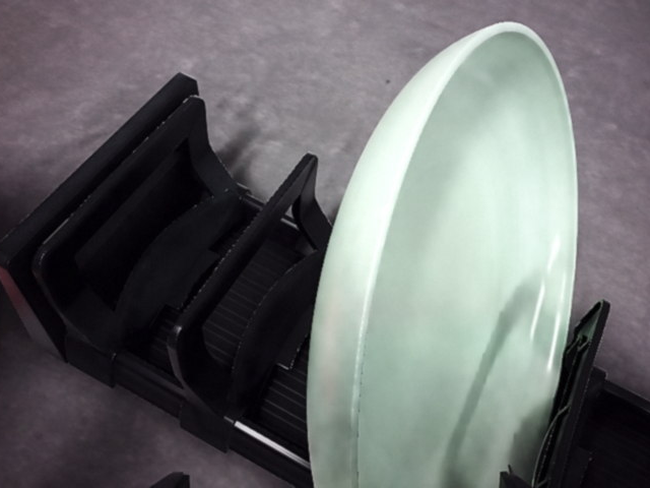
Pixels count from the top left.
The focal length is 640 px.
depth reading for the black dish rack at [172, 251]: 305 millimetres
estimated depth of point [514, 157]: 269 millimetres
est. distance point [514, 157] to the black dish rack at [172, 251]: 161 millimetres
